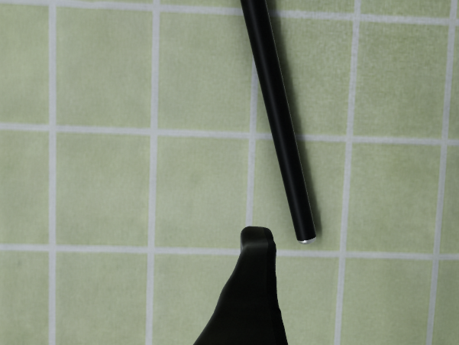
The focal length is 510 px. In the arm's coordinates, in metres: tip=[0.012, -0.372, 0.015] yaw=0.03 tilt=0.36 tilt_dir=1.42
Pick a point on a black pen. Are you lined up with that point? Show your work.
Black pen: at (278, 119)
Where the gripper would land: (315, 200)
Gap right in the image ≈ -0.016 m
Gap up in the image ≈ 0.032 m
Image right, in the arm's axes = (cos(yaw), sin(yaw)) = (cos(0.03), sin(0.03)) = (1.000, 0.030)
Image up, in the arm's axes = (-sin(yaw), cos(yaw)) = (-0.030, 1.000)
Move = gap right * image right + gap up * image up = -0.016 * (1.000, 0.030) + 0.032 * (-0.030, 1.000) = (-0.017, 0.032) m
New position = tip + move = (0.012, -0.372) + (-0.017, 0.032) = (-0.005, -0.340) m
Distance to move = sqrt((-0.017)^2 + 0.032^2) = 0.036 m
Lined up (within 0.02 m)? 0.036 >= 0.02, so no
